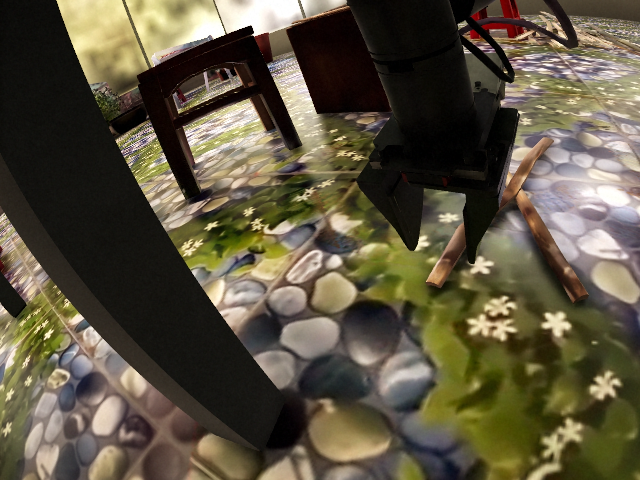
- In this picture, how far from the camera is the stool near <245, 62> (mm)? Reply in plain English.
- Roughly 527 millimetres.
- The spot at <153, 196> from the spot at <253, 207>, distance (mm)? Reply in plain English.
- 366 millimetres or so.
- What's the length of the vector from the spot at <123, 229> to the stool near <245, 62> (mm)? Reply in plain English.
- It comes to 526 millimetres.
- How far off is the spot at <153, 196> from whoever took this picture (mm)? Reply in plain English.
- The spot at <153, 196> sits about 694 millimetres away.
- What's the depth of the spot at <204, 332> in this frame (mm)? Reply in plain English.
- Estimated at 146 millimetres.
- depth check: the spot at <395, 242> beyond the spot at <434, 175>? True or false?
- True
